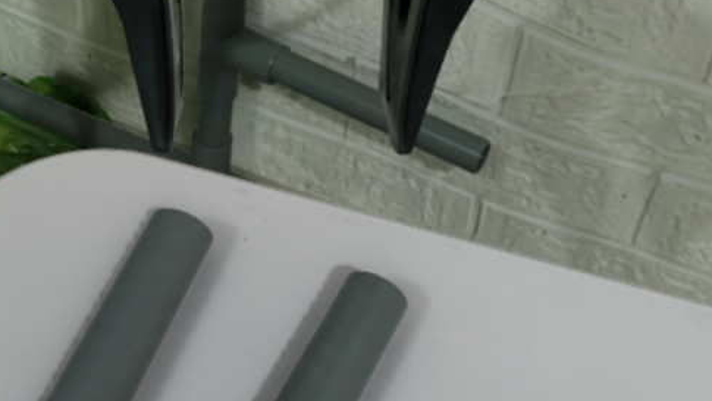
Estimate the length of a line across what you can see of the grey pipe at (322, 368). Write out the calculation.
Physical size: about 2.6 cm
Endpoints: (300, 355), (363, 392)
Size in pixels = sqrt((363 - 300)^2 + (392 - 355)^2) = 73 px
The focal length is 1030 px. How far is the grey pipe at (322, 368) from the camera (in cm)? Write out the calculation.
Depth = focal length * physical size / size in pixels = 1030 * 2.6 / 73 = 36.7 cm
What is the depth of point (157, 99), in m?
0.224
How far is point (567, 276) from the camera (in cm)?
42.9
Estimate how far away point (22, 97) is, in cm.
73.8
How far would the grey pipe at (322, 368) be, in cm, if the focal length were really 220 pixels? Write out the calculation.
Depth = focal length * physical size / size in pixels = 220 * 2.6 / 73 = 7.8 cm
